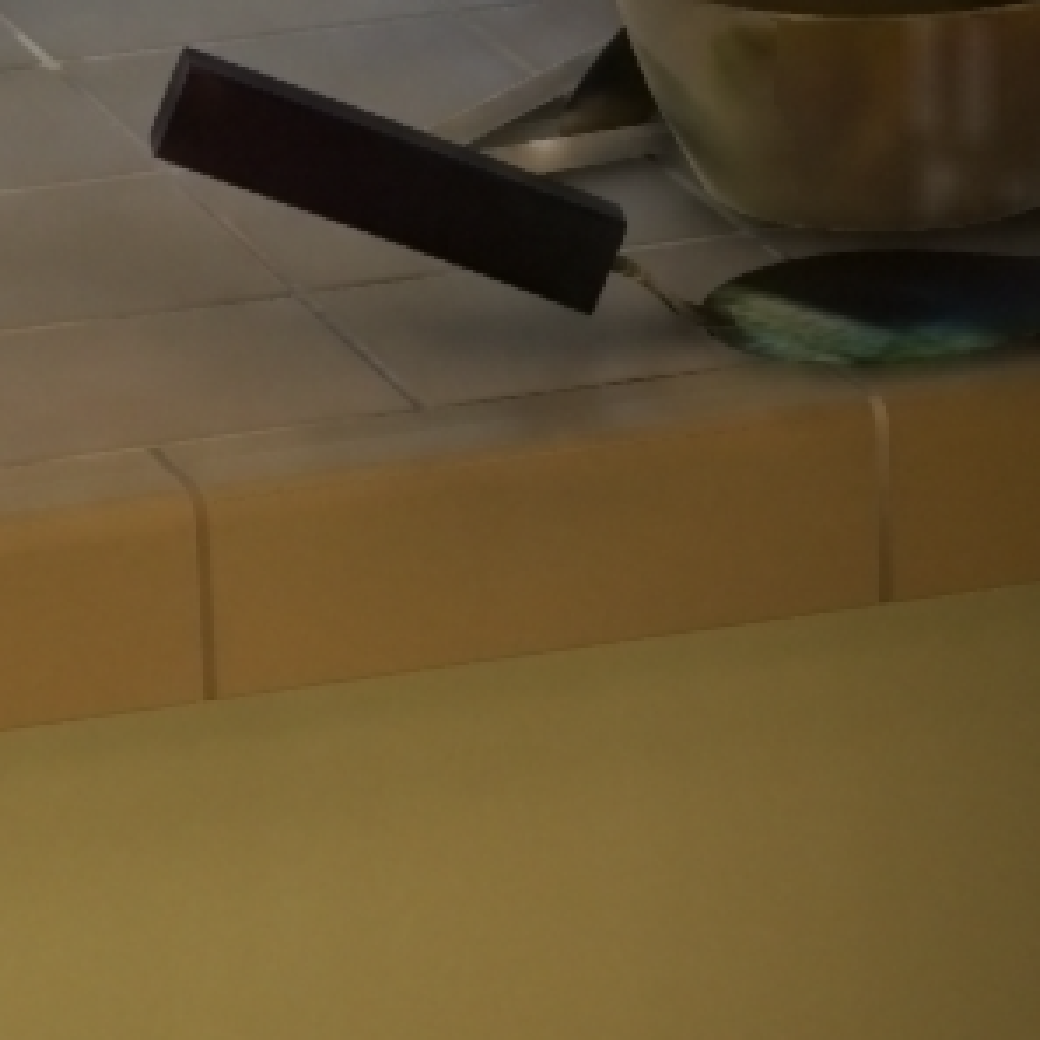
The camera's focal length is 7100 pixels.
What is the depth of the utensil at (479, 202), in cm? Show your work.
Physical size: about 20.1 cm
Endpoints: (154, 122), (1025, 338)
Size in the image = sqrt((1025 - 154)^2 + (338 - 122)^2) = 897 px
Depth = focal length * physical size / size in the image = 7100 * 20.1 / 897 = 159.1 cm
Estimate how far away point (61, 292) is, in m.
1.681
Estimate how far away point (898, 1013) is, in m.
1.644
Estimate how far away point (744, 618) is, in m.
1.569
